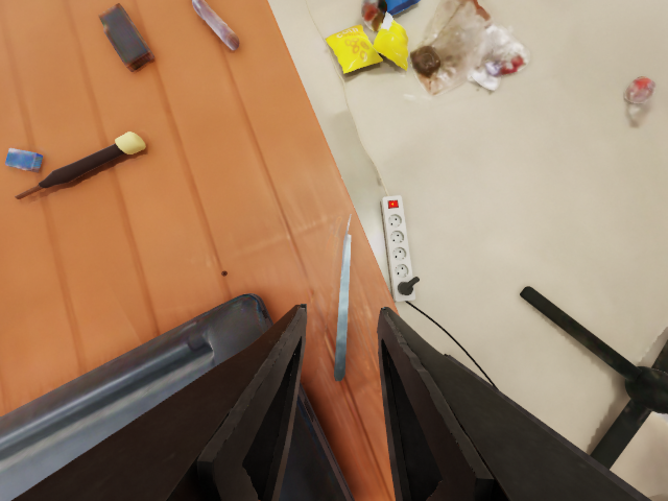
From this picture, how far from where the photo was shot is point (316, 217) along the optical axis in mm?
157

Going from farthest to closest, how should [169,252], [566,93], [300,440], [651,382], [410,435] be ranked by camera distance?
1. [566,93]
2. [651,382]
3. [169,252]
4. [300,440]
5. [410,435]

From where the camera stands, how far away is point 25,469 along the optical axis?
11.7 cm

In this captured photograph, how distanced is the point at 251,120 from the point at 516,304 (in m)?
0.76

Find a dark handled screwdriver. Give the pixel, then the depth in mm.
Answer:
(78,168), 155 mm

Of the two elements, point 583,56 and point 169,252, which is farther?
point 583,56

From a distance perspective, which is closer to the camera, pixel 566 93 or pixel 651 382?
pixel 651 382

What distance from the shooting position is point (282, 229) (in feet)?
0.51

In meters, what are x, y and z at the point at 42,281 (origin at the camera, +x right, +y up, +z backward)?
(-0.224, -0.024, -0.155)

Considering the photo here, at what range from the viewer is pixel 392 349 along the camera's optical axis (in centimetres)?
6.7

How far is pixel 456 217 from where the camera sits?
60.6 centimetres

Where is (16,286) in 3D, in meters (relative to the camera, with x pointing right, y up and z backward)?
(-0.244, -0.028, -0.154)

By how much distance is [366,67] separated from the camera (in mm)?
669

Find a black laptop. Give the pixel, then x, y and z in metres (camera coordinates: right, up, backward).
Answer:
(323, 436), at (-0.007, -0.123, -0.133)

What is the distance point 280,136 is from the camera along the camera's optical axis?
16.5cm

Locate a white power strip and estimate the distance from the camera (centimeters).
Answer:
(406, 283), 53.6 centimeters

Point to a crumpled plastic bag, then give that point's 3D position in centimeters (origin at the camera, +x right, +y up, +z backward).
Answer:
[436,71], at (32.7, 56.9, -63.9)

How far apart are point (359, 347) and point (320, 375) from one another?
3.4 centimetres

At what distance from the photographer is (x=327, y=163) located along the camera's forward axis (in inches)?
6.37

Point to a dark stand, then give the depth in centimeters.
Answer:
(646, 392), 48.4 centimeters

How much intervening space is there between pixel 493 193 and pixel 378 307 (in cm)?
68.3

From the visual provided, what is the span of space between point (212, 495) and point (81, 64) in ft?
1.05
